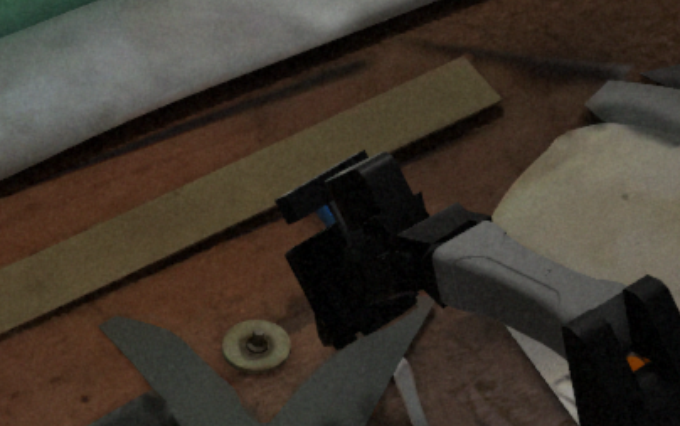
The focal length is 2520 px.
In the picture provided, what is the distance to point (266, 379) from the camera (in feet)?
7.909

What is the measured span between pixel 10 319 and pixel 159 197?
0.700ft

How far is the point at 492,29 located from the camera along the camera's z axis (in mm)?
2769

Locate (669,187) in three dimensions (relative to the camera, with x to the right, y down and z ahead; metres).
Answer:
(0.334, -0.026, 2.569)

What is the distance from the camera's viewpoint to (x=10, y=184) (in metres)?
2.590

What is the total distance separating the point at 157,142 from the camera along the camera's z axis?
2637 mm

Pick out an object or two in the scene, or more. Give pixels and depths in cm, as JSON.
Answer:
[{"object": "gray flat offcut", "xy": [672, 76], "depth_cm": 270.9}, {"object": "thin white curved strip", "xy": [409, 383], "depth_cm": 240.7}]

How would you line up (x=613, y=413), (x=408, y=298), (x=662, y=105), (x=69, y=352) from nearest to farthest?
(x=613, y=413) → (x=408, y=298) → (x=69, y=352) → (x=662, y=105)

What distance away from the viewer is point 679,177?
101.44 inches

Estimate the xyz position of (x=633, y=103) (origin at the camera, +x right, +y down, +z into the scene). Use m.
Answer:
(0.310, -0.116, 2.672)

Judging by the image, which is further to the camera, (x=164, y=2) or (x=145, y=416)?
(x=164, y=2)

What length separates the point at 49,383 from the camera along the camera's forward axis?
240.3 centimetres

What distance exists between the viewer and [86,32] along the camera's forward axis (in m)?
2.653

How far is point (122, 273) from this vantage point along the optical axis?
2.491 m

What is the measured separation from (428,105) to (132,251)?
1.200 feet

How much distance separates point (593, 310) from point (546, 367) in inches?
18.97

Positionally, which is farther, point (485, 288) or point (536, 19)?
point (536, 19)

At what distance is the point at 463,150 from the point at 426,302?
9.06 inches
